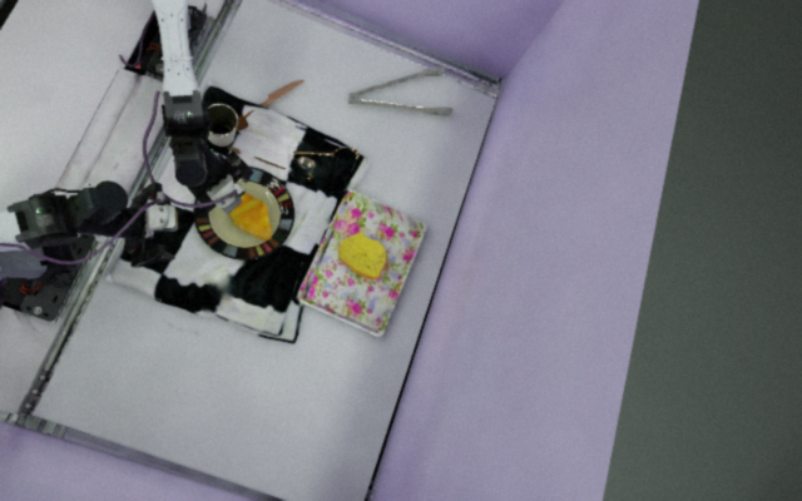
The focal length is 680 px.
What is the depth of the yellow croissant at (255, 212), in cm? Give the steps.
Real size: about 8.1 cm
Edges: (246, 232), (262, 200)
Size in the image = sqrt((262 - 246)^2 + (232 - 200)^2) = 36 px
Depth = focal length * real size / size in the image = 680 * 8.1 / 36 = 153.0 cm
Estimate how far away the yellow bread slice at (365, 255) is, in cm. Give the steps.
Real size: about 11.4 cm
Edges: (342, 241), (383, 267)
Size in the image = sqrt((383 - 342)^2 + (267 - 241)^2) = 49 px
Depth = focal length * real size / size in the image = 680 * 11.4 / 49 = 158.2 cm
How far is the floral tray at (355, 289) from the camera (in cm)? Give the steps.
Real size: about 30.3 cm
Edges: (337, 319), (388, 206)
Size in the image = sqrt((388 - 337)^2 + (319 - 206)^2) = 124 px
Depth = focal length * real size / size in the image = 680 * 30.3 / 124 = 166.2 cm
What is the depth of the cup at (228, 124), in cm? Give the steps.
Real size: about 8.9 cm
Edges: (228, 106), (228, 144)
Size in the image = 144 - 106 = 38 px
Depth = focal length * real size / size in the image = 680 * 8.9 / 38 = 159.3 cm
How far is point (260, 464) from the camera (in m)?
1.440
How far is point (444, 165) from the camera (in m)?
1.720
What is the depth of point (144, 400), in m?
1.421
